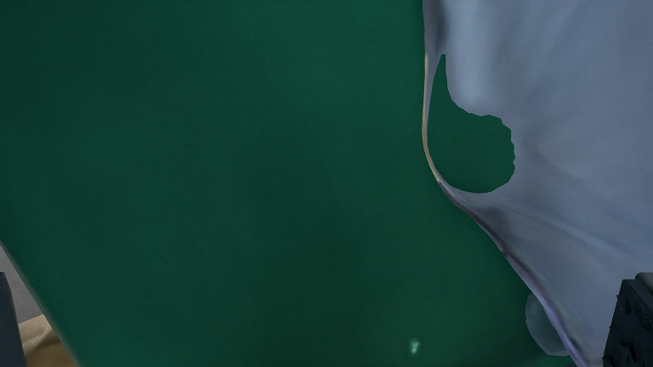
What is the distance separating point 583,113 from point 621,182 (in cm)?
3.0

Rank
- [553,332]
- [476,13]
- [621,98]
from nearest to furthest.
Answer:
[476,13] < [621,98] < [553,332]

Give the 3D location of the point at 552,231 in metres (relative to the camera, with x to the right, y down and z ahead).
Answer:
(0.079, 0.017, 0.217)

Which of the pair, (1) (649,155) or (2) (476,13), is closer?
(2) (476,13)

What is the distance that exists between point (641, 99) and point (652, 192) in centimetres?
3.5

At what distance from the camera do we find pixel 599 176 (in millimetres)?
219

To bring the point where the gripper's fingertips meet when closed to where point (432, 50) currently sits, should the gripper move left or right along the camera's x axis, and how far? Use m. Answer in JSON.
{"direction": "right", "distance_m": 0.035}

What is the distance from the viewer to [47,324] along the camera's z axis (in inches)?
33.15

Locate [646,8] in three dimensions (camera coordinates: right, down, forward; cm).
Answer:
(10.0, -5.5, 19.3)

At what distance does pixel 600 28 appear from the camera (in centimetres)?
19.7

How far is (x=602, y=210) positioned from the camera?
221mm

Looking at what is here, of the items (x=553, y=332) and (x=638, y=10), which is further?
(x=553, y=332)

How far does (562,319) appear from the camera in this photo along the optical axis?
222 mm

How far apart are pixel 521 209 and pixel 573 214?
0.064ft

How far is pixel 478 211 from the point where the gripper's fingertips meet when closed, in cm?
12.8

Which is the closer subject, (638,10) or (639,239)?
(638,10)

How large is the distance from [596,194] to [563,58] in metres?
0.052

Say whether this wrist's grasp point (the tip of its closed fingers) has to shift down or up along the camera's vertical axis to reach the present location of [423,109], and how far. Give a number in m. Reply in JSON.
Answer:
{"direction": "up", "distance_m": 0.047}

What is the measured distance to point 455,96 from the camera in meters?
0.202

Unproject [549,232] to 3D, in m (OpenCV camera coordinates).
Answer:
(0.078, 0.017, 0.217)

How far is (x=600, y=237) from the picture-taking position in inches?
8.62

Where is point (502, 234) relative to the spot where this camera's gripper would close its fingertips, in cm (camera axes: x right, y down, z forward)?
(6.5, -0.5, 12.0)

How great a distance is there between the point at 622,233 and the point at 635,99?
4.8 cm

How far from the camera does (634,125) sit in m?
0.213

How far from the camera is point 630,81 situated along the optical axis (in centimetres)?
20.6

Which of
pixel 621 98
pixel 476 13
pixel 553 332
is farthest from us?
pixel 553 332

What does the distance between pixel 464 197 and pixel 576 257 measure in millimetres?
45
